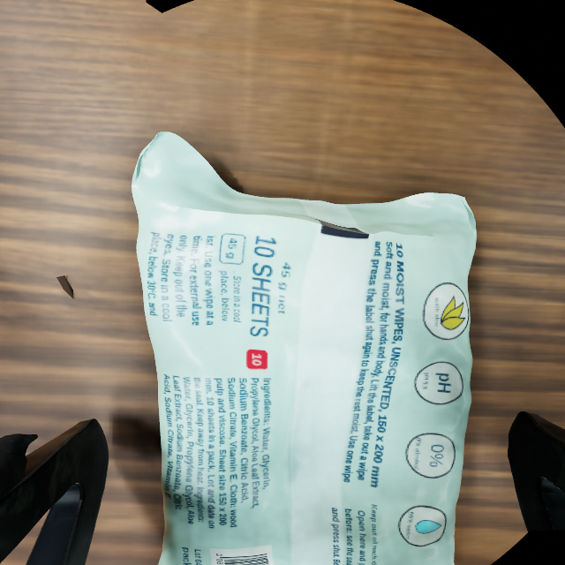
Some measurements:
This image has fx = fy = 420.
**Question:** Check whether the end effector's approach axis comes within 4.7 centimetres of the spot at (146, 6).
**Answer:** no

**Question:** How far does the spot at (473, 80) sit from the gripper fingertips, in centimetres? Digits only.
**Answer:** 9.9

**Question:** Need to know: does aligning with the spot at (518, 202) require a leftward move of the jaws?
**Answer:** no

**Question:** How far does the spot at (518, 202) lie from the point of view of this shot, in centimetres? Digits only.
**Answer:** 11.0

**Question:** How much farther forward along the gripper's pointing direction is the spot at (146, 6) than the fingertips, in centimetres? Digits only.
**Answer:** 3.1

